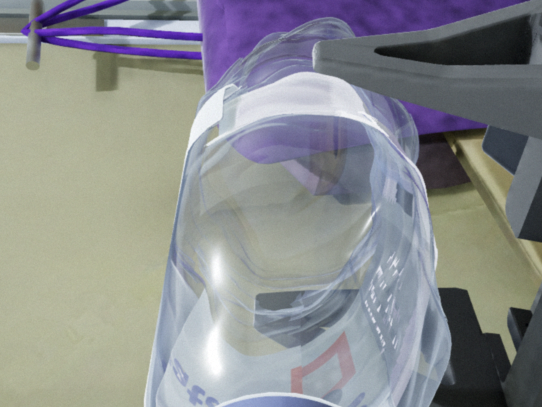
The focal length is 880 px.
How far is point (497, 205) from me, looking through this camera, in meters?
0.929
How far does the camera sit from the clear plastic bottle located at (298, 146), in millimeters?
140
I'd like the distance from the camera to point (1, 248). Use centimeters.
96.8
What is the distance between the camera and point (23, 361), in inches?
35.3
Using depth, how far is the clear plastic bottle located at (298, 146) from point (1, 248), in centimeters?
88.2
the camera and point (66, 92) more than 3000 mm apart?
No.
